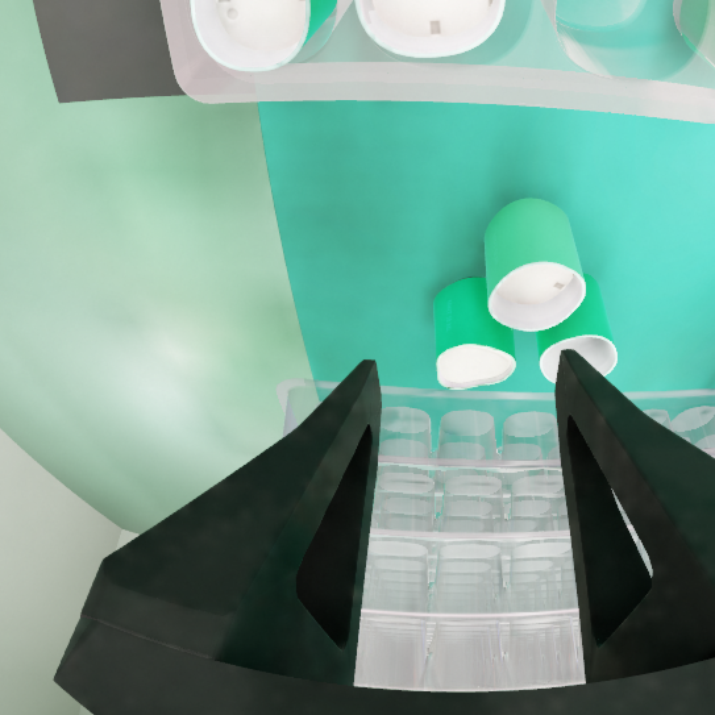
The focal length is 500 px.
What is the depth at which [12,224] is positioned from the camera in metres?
1.344

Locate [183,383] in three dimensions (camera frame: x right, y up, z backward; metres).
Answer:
(-0.676, -0.125, -1.889)

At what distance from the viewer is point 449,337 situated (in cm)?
17.1

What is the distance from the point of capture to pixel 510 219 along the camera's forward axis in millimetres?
147

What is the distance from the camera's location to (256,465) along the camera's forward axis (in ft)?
0.243

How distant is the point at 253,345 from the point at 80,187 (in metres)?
0.712

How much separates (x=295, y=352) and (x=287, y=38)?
4.891 feet

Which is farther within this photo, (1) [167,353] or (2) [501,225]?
(1) [167,353]

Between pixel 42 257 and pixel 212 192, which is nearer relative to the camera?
pixel 212 192

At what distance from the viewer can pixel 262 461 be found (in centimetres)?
7.5

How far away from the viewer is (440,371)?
0.603 ft

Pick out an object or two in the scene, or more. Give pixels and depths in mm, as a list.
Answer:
- green cylinder (545, 257): 132 mm

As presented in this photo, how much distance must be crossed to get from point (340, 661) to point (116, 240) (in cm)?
144.9

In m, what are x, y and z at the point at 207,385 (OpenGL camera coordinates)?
(-0.568, -0.122, -1.858)

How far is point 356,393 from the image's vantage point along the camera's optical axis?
96mm

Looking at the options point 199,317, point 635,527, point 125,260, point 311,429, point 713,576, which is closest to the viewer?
point 713,576

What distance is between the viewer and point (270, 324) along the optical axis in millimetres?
1483

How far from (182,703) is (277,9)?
0.124 meters
